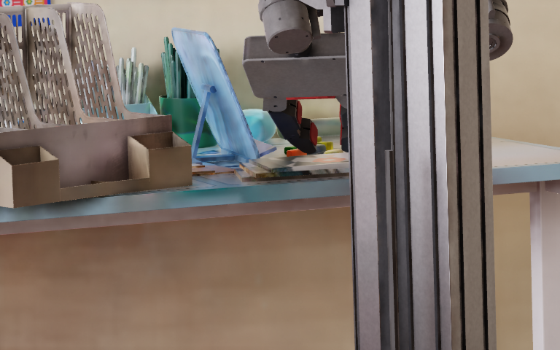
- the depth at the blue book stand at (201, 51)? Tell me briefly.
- Looks like 341 cm.
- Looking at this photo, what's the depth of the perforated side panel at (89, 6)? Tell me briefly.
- It's roughly 328 cm from the lens.
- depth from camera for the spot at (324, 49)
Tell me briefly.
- Roughly 319 cm from the viewpoint.
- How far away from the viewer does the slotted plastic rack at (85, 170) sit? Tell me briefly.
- The slotted plastic rack at (85, 170) sits about 306 cm away.
